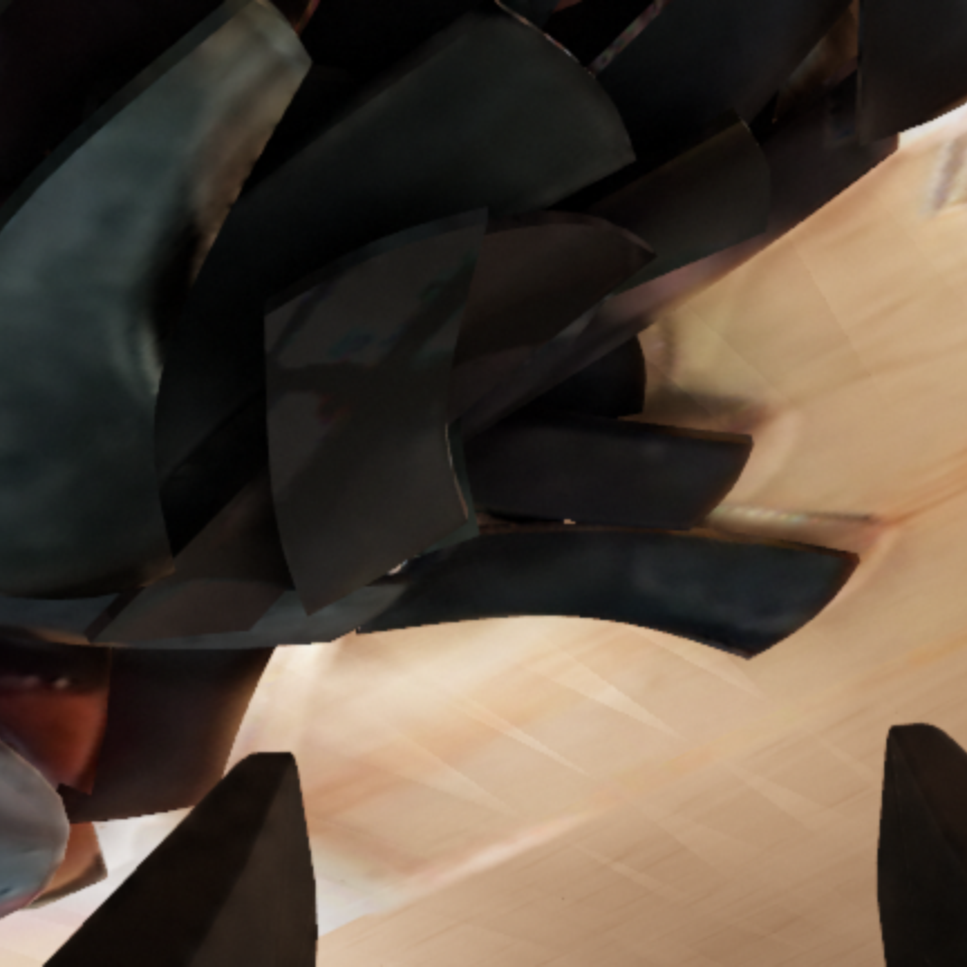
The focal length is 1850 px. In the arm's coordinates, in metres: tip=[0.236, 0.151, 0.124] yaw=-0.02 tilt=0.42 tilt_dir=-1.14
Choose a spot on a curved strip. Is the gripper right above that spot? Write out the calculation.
Curved strip: pixel (54, 260)
Going straight down, the gripper lands at: (464, 287)
Gap right in the picture ≈ -0.027 m
Gap up in the picture ≈ 0.017 m
Picture right, in the arm's axes = (cos(yaw), sin(yaw)) = (cos(-0.02), sin(-0.02)) = (1.000, -0.020)
Picture up, in the arm's axes = (-sin(yaw), cos(yaw)) = (0.020, 1.000)
Move = gap right × picture right + gap up × picture up = -0.027 × (1.000, -0.020) + 0.017 × (0.020, 1.000) = (-0.027, 0.018) m
Target = tip + move = (0.236, 0.151) + (-0.027, 0.018) = (0.209, 0.169) m
Distance to move = √((-0.027)² + 0.018²) = 0.032 m
Lined up (within 0.02 m)? 0.032 ≥ 0.02, so no
